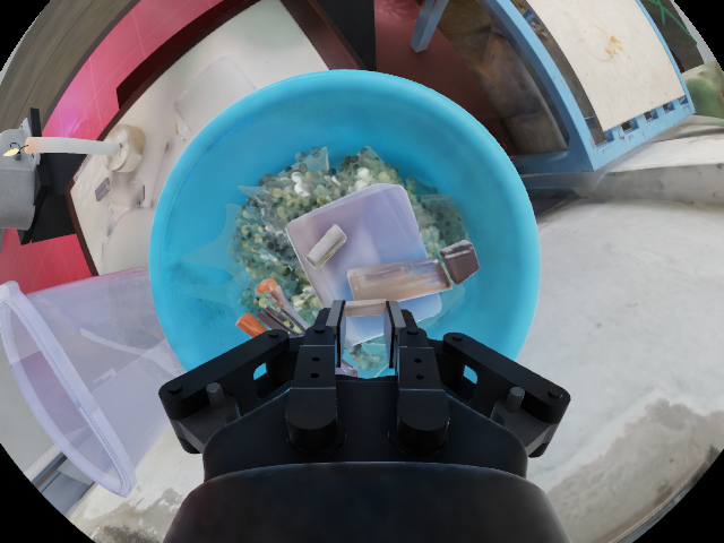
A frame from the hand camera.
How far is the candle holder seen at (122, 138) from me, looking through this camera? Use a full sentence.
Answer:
The distance between the lens and the candle holder seen at (122, 138) is 0.207 m.
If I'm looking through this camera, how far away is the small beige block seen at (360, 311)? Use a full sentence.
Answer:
The estimated depth of the small beige block seen at (360, 311) from the camera is 0.156 m.
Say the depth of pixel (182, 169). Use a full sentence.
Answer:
The depth of pixel (182, 169) is 0.140 m.
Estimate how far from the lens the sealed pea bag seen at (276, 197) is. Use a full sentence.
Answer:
From the viewpoint of this photo, the sealed pea bag seen at (276, 197) is 0.185 m away.
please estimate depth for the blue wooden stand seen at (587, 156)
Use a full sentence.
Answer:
From where the picture was taken, the blue wooden stand seen at (587, 156) is about 0.325 m away.
